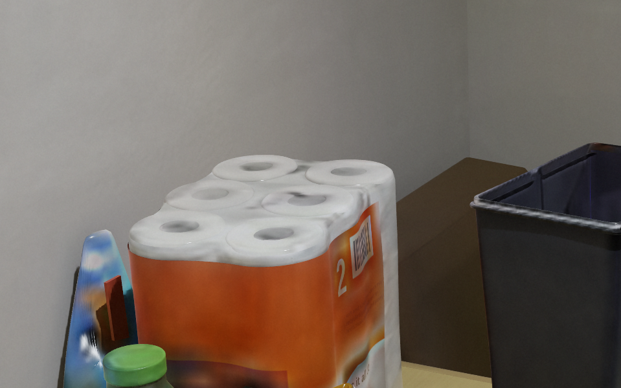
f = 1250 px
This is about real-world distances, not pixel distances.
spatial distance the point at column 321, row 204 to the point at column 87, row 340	0.3 m
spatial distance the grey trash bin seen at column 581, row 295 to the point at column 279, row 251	0.3 m
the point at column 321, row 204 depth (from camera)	1.3 m
